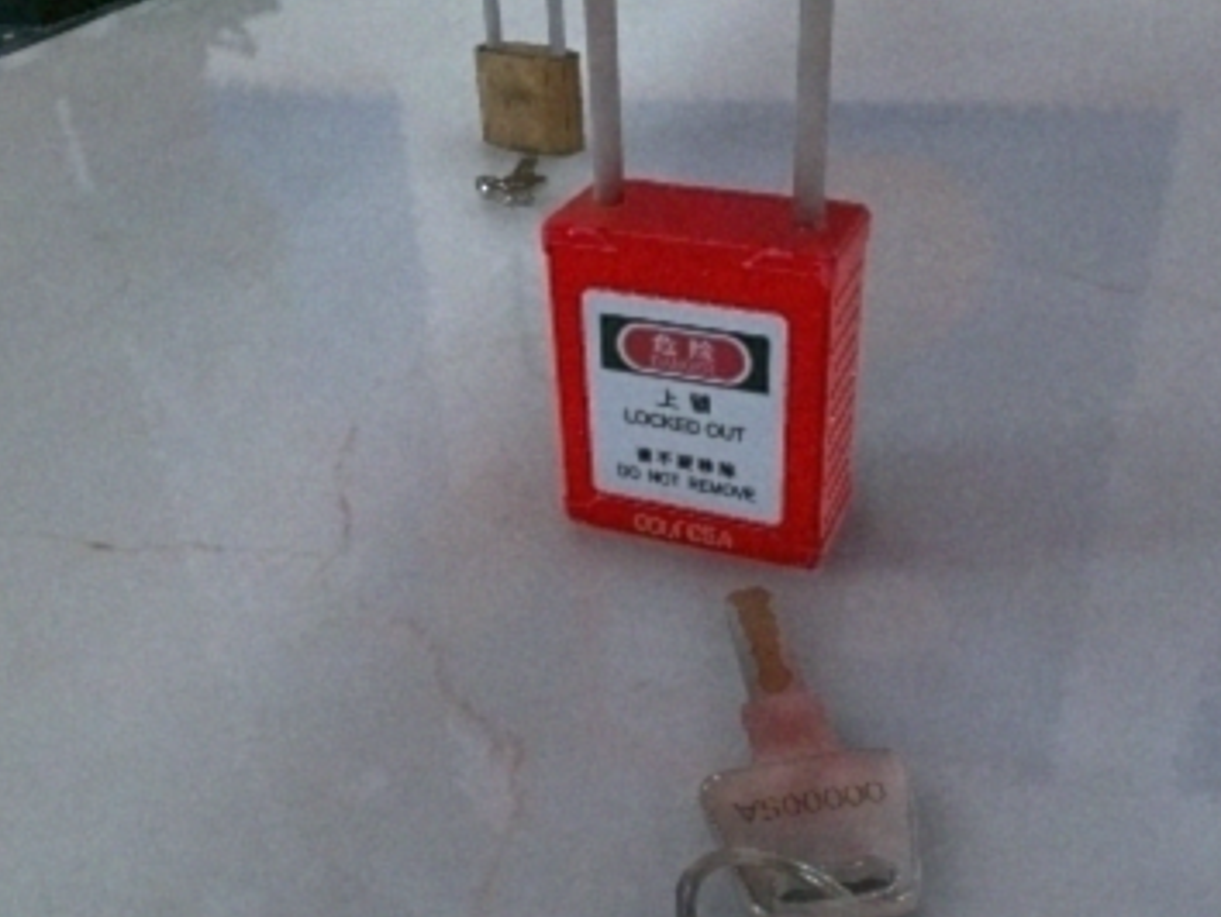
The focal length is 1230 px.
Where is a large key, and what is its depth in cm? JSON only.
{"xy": [812, 825], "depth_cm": 12.6}
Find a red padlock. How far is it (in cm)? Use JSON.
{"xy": [643, 274], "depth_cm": 15.4}
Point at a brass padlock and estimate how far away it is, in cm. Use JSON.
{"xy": [515, 81], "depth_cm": 32.1}
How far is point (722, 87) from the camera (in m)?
0.384
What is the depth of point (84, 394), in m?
0.220
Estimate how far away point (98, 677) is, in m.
0.154
